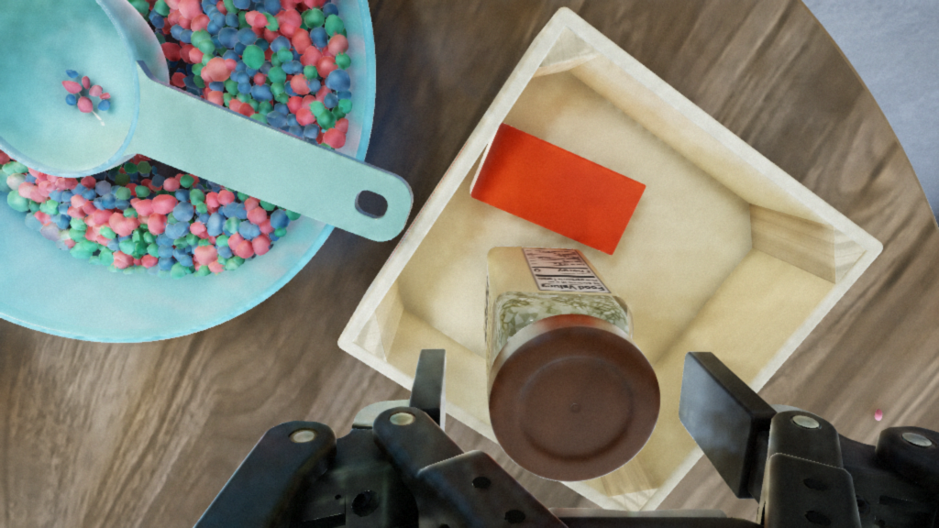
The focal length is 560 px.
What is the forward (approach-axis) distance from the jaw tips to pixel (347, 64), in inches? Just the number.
1.4

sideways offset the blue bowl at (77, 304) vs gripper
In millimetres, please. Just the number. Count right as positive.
-161

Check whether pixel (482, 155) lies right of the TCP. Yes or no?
No.

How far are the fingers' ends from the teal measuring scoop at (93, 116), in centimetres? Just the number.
18.0

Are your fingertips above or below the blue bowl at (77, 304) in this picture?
Below.

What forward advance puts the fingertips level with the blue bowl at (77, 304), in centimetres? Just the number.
3.3

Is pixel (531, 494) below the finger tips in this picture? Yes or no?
Yes.

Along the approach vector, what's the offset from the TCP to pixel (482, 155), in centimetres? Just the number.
8.4

